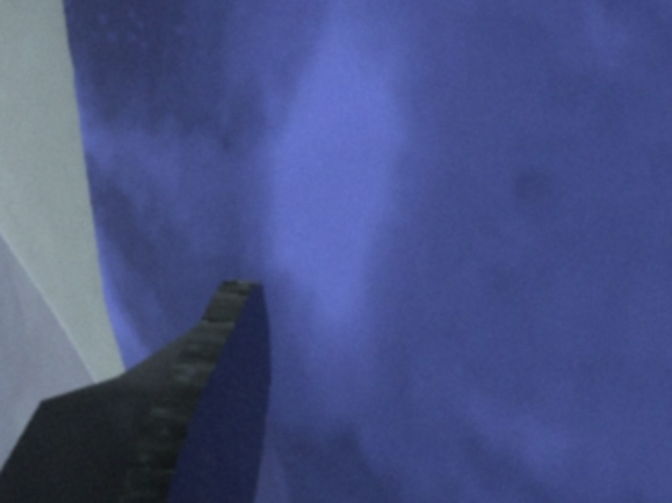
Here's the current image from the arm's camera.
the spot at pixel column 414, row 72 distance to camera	9.0 inches
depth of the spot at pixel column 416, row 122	9.0 inches
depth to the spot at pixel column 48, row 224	21.0 inches
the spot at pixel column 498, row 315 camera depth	8.5 inches
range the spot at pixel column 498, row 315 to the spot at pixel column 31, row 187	14.1 inches
